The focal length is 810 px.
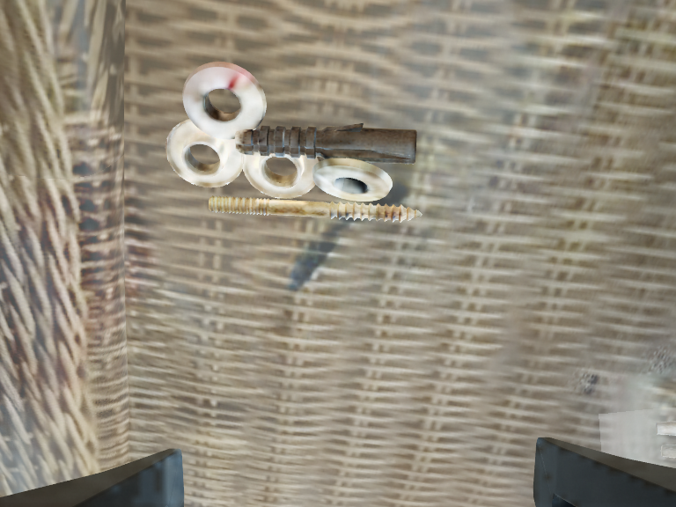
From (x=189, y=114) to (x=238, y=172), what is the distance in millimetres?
24

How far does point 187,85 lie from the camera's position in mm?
228

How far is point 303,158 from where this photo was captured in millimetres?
244

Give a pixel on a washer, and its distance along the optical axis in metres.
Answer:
[252, 105], 0.230 metres

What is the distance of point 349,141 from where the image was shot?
231 millimetres

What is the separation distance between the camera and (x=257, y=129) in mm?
236

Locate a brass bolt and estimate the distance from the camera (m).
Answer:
(341, 211), 0.251 m

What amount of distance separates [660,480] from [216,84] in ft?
0.52

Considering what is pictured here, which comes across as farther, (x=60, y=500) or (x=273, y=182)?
(x=273, y=182)

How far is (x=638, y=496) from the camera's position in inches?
4.72

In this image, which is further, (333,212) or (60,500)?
(333,212)

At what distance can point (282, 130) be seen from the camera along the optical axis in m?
0.23

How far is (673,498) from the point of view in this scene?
109 millimetres

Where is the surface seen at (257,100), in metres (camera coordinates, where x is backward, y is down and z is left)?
(-0.229, -0.043, 0.023)

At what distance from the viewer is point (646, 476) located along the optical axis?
121mm

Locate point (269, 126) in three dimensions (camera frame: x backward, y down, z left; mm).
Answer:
(-237, -37, 20)

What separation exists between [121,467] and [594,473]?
8.3 cm

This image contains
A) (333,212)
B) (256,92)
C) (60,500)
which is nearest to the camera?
(60,500)
